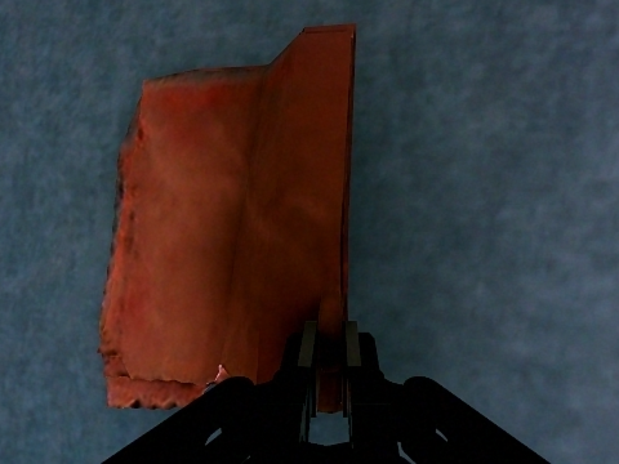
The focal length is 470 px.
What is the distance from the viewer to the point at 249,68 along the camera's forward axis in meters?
0.263

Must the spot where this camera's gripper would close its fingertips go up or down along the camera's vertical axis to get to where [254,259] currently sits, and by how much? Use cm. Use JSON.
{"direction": "up", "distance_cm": 3.7}

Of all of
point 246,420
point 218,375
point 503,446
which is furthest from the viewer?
point 218,375

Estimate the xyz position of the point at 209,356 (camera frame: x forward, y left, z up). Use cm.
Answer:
(24.7, 5.2, -6.5)

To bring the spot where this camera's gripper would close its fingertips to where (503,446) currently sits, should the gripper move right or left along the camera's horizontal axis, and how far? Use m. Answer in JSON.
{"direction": "right", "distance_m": 0.044}

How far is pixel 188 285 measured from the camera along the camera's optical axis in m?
0.257

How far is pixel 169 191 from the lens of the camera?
0.267 m

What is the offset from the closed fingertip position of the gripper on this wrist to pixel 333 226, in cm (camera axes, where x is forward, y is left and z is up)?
(0.9, -0.1, 5.2)

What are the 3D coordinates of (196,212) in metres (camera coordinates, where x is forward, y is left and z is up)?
(0.260, 0.061, 0.011)

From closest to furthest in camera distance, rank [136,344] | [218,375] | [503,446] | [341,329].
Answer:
[503,446] < [341,329] < [218,375] < [136,344]

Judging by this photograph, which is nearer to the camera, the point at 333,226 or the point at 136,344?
the point at 333,226

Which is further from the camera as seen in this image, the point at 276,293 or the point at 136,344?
the point at 136,344

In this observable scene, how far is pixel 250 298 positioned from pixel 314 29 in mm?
132

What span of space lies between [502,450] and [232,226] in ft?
0.552

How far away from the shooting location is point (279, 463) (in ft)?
0.388

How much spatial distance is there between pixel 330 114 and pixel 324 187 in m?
0.035

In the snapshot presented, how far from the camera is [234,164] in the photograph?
0.254 metres

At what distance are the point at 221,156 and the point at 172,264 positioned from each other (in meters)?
0.065

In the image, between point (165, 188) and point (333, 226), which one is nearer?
point (333, 226)

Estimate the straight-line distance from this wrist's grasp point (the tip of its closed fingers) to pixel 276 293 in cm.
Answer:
3.5

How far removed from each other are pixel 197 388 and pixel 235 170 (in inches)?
4.71

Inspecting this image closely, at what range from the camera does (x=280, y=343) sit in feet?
0.687

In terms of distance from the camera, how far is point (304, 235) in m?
0.209

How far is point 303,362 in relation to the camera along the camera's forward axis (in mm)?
171

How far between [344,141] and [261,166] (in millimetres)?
46

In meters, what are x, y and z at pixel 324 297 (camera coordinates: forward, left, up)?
(0.200, -0.006, -0.028)

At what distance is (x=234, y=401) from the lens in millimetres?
150
